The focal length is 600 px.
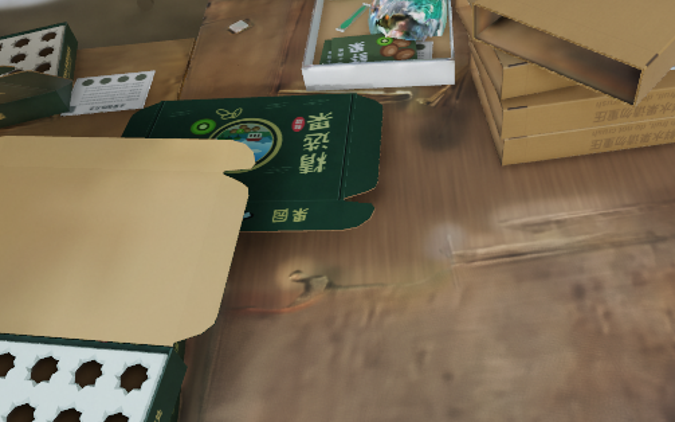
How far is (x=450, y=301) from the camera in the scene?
3.315 feet

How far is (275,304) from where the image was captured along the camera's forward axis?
1.057m

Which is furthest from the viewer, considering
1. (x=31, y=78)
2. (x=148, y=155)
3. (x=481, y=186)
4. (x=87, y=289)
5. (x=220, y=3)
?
(x=220, y=3)

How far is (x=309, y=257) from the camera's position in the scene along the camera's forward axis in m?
1.110

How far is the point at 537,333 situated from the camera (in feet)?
3.122

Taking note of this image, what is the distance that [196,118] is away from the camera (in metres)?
1.290

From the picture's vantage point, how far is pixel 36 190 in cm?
107.7

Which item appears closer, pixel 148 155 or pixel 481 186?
pixel 148 155

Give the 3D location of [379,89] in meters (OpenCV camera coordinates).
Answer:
(0.096, -0.281, 1.380)

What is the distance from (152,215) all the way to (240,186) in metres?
0.153

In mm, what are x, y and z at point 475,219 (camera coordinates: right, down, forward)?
(257, 16, 1109)

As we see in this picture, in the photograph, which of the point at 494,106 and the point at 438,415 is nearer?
the point at 438,415

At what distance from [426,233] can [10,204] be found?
2.401 feet

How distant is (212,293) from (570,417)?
1.814ft

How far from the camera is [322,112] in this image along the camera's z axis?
124.9 centimetres

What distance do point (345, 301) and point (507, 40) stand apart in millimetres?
545

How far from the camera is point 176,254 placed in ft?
3.155
